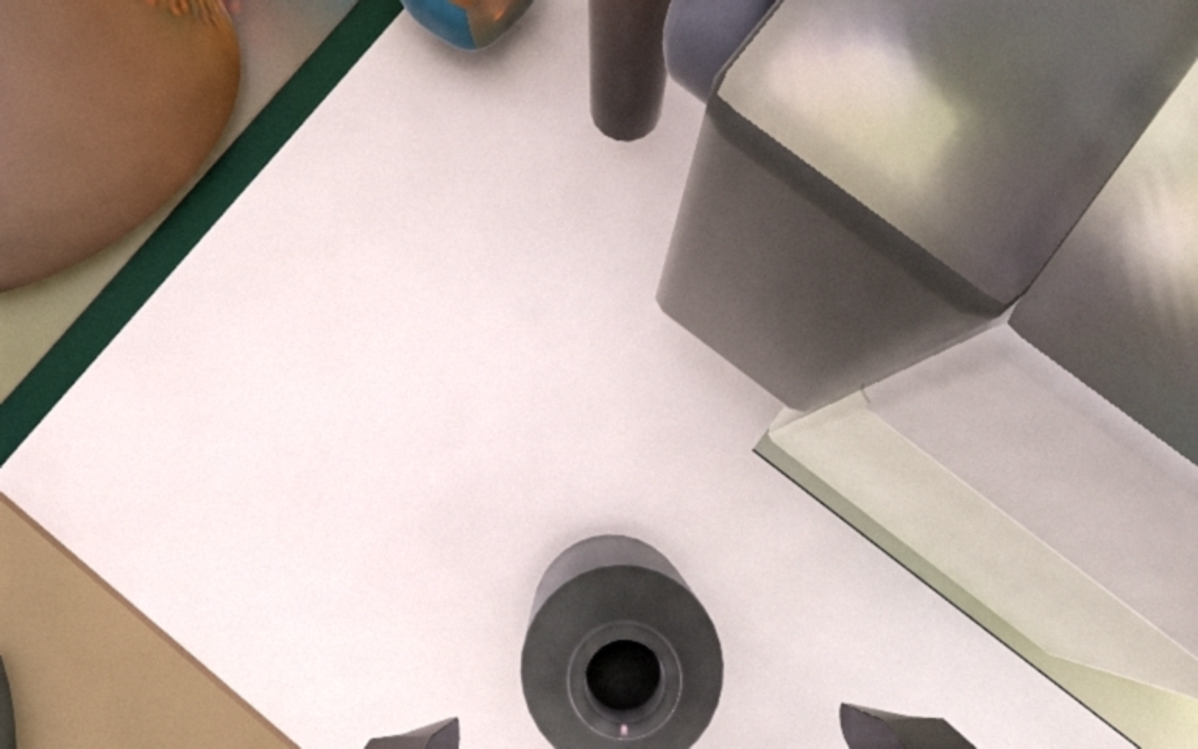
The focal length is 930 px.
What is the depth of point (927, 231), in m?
0.158
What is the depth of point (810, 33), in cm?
16.3
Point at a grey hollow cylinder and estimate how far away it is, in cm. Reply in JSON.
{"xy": [615, 606], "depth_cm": 23.8}
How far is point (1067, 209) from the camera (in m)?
0.159
